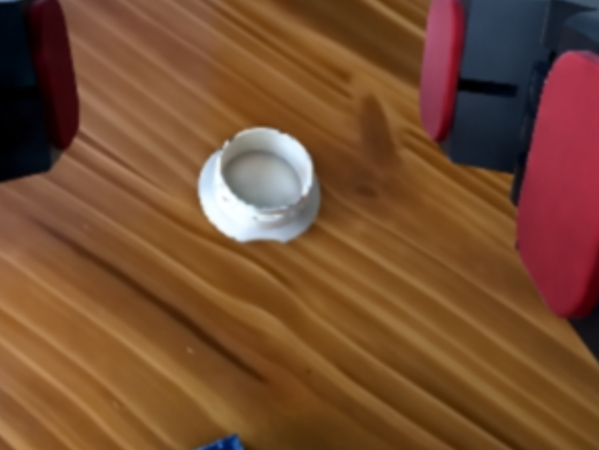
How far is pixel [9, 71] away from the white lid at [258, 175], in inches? About 7.8 in
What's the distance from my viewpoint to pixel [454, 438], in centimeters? About 27.6 cm
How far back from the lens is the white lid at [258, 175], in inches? About 12.4 in
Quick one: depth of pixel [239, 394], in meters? About 0.264 m
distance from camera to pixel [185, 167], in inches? About 12.3 in
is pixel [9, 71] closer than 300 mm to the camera Yes
